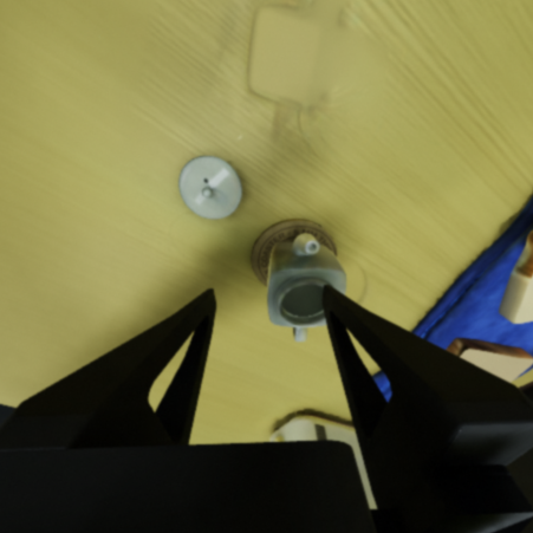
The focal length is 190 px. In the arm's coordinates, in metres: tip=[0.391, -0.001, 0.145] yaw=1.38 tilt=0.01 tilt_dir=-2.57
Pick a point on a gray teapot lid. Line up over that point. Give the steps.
Gray teapot lid: at (221, 192)
Going straight down, the gripper lands at: (268, 234)
Offset right in the image ≈ -0.039 m
Offset up in the image ≈ 0.047 m
Image right, in the arm's axes = (cos(yaw), sin(yaw)) = (cos(1.38), sin(1.38)) = (0.190, 0.982)
Image up, in the arm's axes = (-sin(yaw), cos(yaw)) = (-0.982, 0.190)
Move = offset right * image right + offset up * image up = -0.039 * (0.190, 0.982) + 0.047 * (-0.982, 0.190) = (-0.054, -0.029) m
New position = tip + move = (0.391, -0.001) + (-0.054, -0.029) = (0.337, -0.030) m
Length of the move = sqrt((-0.054)^2 + (-0.029)^2) = 0.061 m
Lined up before moving (within 0.02 m)? 0.061 >= 0.02, so no
